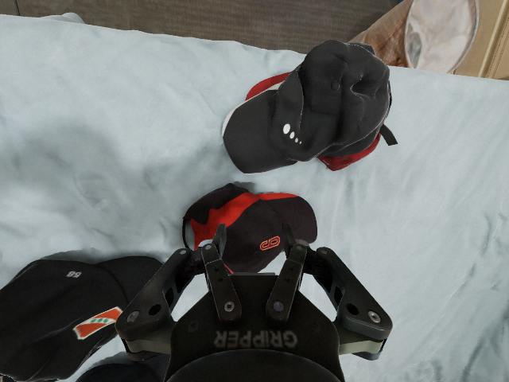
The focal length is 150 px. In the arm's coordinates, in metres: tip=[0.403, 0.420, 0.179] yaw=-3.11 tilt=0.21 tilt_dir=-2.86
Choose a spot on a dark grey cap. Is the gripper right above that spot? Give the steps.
Dark grey cap: at (328, 117)
Spot straight below the gripper: (243, 201)
Error right in the picture ≈ 0.118 m
Error up in the picture ≈ 0.132 m
Picture right, in the arm's axes = (cos(yaw), sin(yaw)) = (cos(-3.11), sin(-3.11)) = (-1.000, -0.032)
Picture up, in the arm's axes = (-sin(yaw), cos(yaw)) = (0.032, -1.000)
Move = error right × picture right + error up × picture up = 0.118 × (-1.000, -0.032) + 0.132 × (0.032, -1.000) = (-0.114, -0.136) m
Goal = tip + move = (0.403, 0.420) + (-0.114, -0.136) = (0.289, 0.284) m
Distance to move = √((-0.114)² + (-0.136)²) = 0.177 m
Lined up (within 0.02 m)? 0.177 ≥ 0.02, so no
